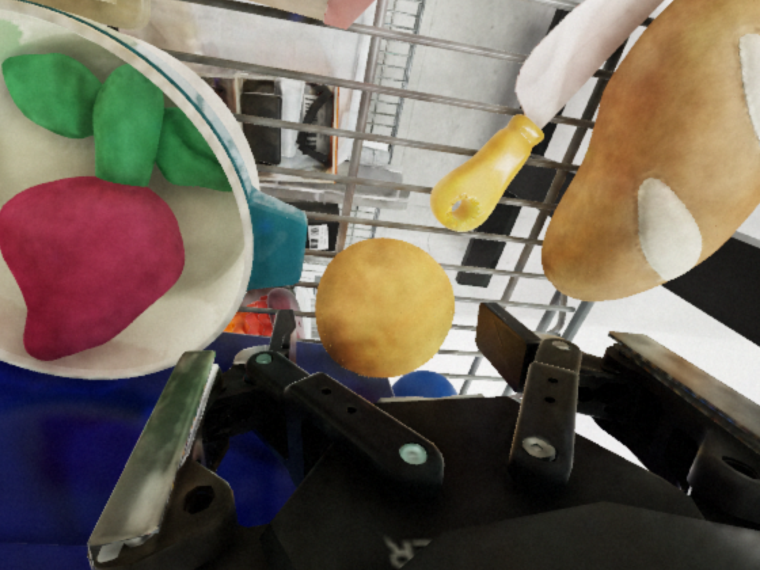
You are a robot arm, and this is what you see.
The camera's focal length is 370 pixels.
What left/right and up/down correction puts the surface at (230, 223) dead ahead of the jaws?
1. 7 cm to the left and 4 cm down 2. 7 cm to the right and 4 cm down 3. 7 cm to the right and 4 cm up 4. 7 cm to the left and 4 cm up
4. 7 cm to the left and 4 cm up
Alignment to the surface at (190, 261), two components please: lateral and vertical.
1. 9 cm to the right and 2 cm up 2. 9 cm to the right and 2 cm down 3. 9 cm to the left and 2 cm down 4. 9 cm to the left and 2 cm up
4. 9 cm to the left and 2 cm up
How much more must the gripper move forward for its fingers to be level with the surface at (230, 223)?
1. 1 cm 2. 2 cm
2. 2 cm
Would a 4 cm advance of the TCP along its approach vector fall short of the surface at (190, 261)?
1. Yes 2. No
2. No
